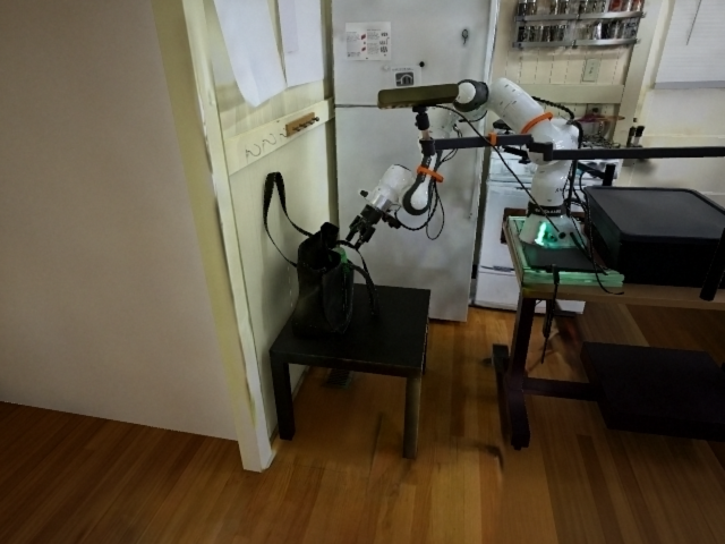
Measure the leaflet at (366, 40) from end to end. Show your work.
True size ~ 19.7 cm
Opposite edges: (346, 40), (390, 40)
Apparent size = 390 - 346 = 44 px
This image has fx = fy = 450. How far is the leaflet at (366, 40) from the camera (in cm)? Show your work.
Depth = focal length * true size / apparent size = 450 * 19.7 / 44 = 201.5 cm
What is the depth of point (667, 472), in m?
1.66
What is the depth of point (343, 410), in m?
1.95
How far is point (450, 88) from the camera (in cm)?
95.5
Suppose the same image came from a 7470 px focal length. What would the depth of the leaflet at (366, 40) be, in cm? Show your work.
Depth = focal length * true size / apparent size = 7470 * 19.7 / 44 = 3344.5 cm
